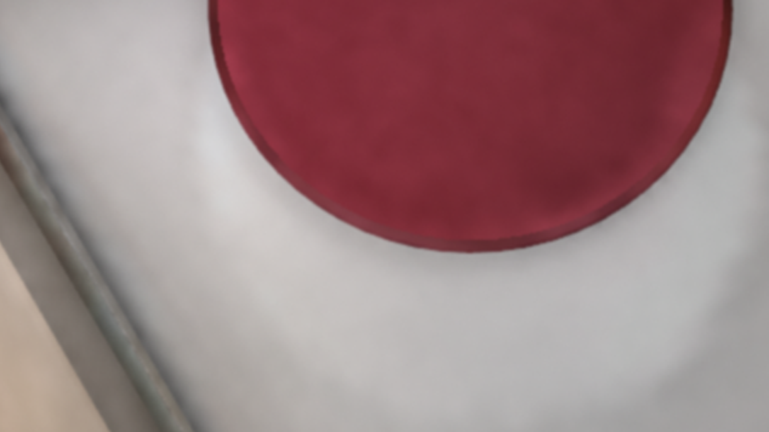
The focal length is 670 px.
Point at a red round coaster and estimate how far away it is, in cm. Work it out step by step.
Location: (404, 48)
Edge pixels: (211, 44), (729, 44)
Size in pixels = 729 − 211 = 518 px
Physical size ≈ 8.6 cm
Depth = focal length × physical size ÷ size in pixels = 670 × 8.6 ÷ 518 = 11.1 cm
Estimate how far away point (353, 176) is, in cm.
11.0
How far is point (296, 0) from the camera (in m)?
0.116
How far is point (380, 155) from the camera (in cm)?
11.0
